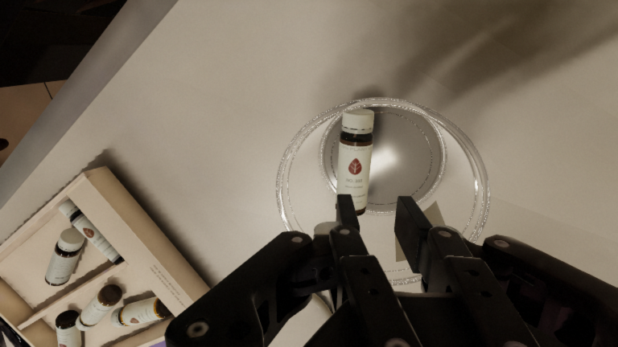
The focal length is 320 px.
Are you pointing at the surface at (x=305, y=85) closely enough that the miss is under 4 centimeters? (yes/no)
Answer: No
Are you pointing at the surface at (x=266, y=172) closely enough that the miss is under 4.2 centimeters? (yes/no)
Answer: No
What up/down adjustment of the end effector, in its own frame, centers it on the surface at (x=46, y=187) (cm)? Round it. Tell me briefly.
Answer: Go 5 centimeters down.
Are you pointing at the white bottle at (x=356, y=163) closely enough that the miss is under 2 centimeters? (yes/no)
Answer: Yes
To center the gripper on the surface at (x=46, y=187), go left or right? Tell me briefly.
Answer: From what I can see, left.
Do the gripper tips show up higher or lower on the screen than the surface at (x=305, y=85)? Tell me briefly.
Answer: In the picture, the gripper tips appear lower than the surface at (x=305, y=85).
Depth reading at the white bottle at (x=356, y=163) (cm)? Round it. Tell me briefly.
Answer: I'd say 22 centimeters.
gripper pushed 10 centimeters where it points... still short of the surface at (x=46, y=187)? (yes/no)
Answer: Yes
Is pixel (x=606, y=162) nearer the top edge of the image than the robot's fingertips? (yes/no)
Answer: Yes.
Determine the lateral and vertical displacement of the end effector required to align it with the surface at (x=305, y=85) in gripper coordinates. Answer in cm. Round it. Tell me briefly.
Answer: You'd move 4 centimeters left and 6 centimeters up.
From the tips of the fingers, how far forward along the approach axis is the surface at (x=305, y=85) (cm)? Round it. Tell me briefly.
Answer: Roughly 10 centimeters.
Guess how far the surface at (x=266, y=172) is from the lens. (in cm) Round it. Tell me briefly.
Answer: About 28 centimeters.
